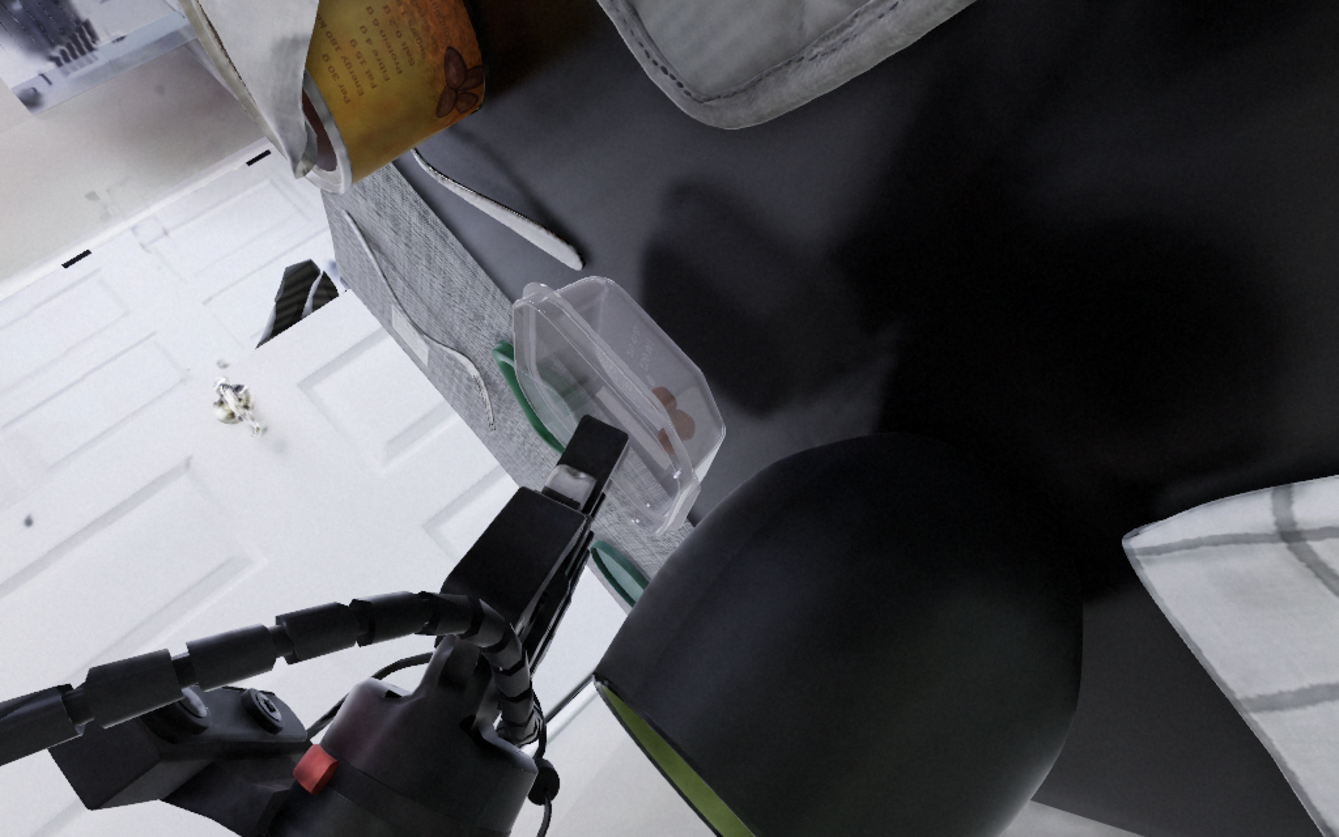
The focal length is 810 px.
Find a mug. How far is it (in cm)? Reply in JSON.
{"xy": [820, 705], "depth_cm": 16.9}
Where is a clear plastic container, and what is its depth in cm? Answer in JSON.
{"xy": [632, 373], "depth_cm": 25.8}
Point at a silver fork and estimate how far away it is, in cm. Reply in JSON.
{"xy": [481, 390], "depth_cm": 57.1}
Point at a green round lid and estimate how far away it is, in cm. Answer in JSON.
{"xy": [632, 585], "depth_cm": 63.5}
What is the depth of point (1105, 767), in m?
0.274
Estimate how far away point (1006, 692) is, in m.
0.176
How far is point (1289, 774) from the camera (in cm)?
17.6
